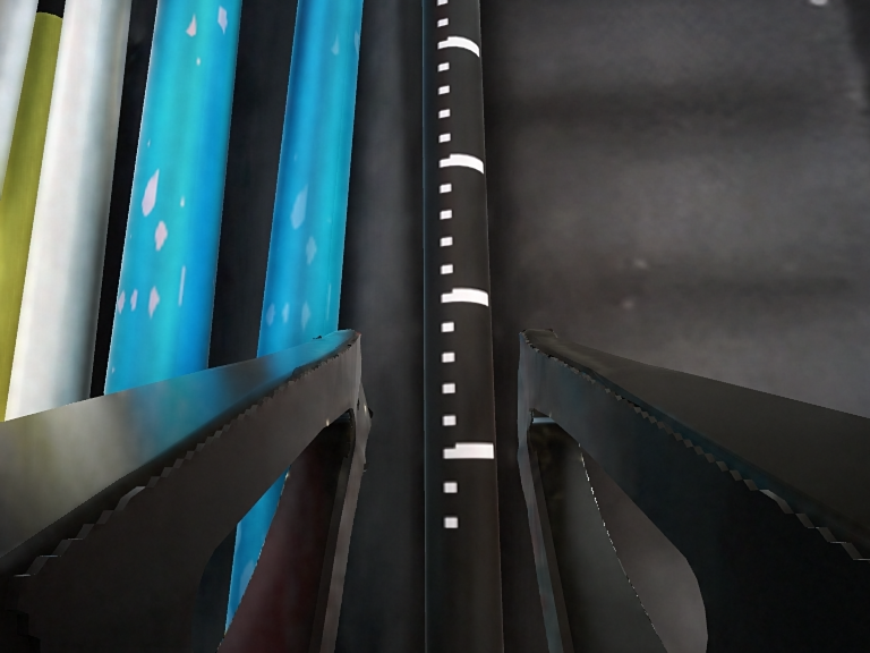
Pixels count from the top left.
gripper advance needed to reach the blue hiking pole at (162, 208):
2.8 centimetres
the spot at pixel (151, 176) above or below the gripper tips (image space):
above
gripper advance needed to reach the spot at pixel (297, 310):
1.5 centimetres
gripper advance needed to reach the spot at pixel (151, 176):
3.2 centimetres
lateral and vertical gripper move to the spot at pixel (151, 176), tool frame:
left by 5.5 centimetres and up by 2.4 centimetres
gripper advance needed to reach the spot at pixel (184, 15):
5.6 centimetres
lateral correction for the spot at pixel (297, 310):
left
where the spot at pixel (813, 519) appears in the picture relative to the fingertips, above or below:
below
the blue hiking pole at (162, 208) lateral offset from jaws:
left by 5.2 centimetres
